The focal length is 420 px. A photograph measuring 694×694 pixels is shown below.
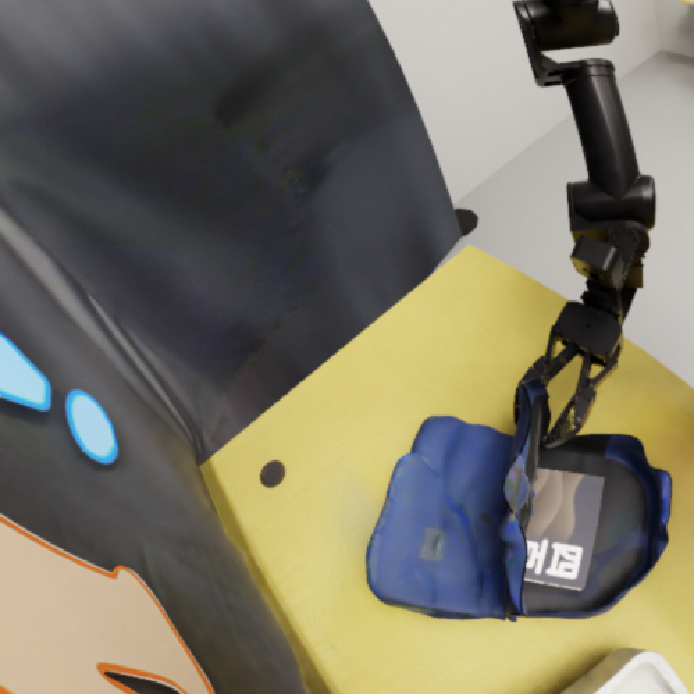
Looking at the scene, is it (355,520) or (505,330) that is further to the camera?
(505,330)

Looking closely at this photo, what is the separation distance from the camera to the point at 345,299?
163.9 cm

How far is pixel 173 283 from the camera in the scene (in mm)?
1061

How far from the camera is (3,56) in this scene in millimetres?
574

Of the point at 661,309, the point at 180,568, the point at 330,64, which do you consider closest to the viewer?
the point at 180,568

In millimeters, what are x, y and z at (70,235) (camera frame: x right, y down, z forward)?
(-613, -268, 771)

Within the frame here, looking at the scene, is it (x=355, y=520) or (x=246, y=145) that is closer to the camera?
(x=355, y=520)

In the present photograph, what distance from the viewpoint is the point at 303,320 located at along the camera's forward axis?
5.040 feet

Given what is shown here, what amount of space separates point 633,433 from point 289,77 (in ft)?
4.210

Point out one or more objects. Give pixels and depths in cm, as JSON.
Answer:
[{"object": "blue bag", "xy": [462, 545], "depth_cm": 49.2}]

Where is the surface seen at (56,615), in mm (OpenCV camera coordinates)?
(-156, 144, 152)

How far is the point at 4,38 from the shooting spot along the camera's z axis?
55.8cm

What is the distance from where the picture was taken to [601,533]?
1.512ft

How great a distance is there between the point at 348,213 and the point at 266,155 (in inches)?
16.35

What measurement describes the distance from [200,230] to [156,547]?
3.056 ft

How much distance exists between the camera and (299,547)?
0.639 m

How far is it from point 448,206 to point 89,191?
1559 mm

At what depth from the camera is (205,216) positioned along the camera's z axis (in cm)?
109.9
